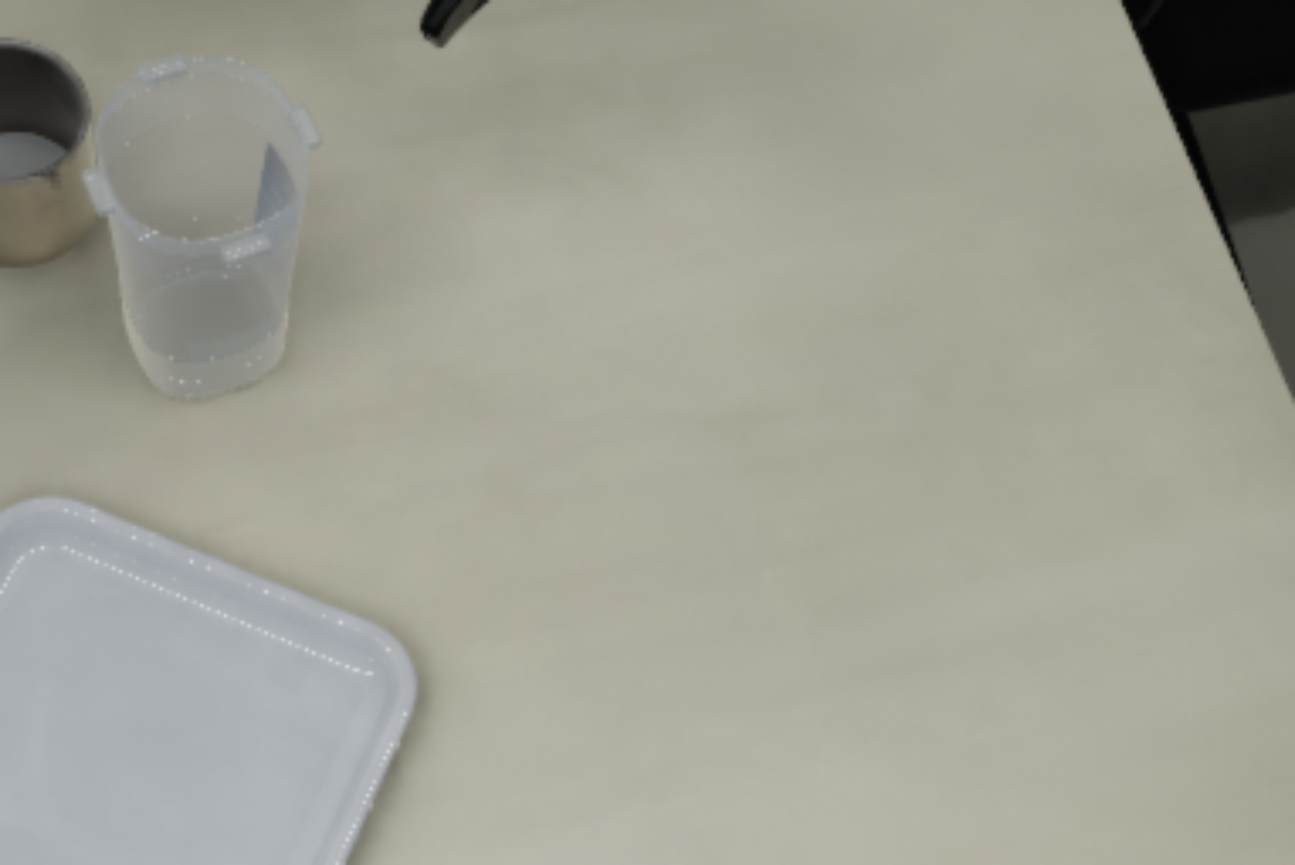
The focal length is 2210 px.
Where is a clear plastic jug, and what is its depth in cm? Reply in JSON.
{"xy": [235, 154], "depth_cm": 92.4}
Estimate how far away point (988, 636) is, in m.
1.03
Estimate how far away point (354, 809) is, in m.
0.91
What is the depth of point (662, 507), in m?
1.01
